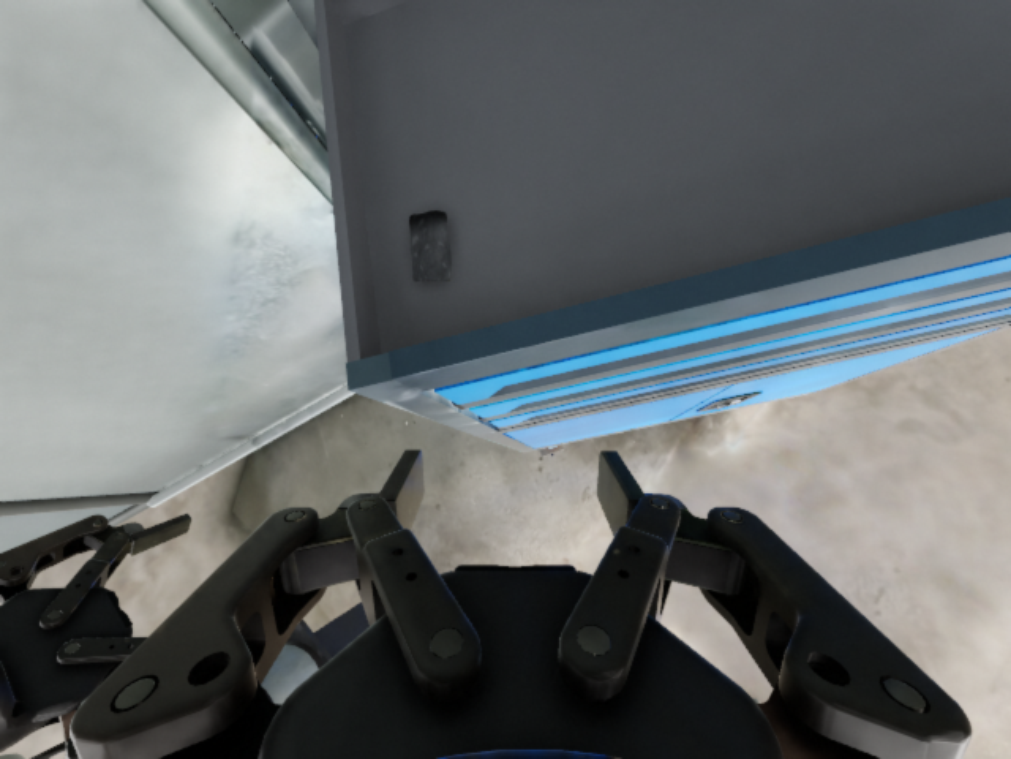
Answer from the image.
Looking at this photo, is the dark rectangular slab or the blue drawer @ (795, 340) farther from where the picture was taken?

the blue drawer

Planning a pinch grasp on the dark rectangular slab: how wide is it?

3.3 centimeters

Tell me the distance from the camera to the blue cabinet door @ (741, 394).

72.8 centimeters

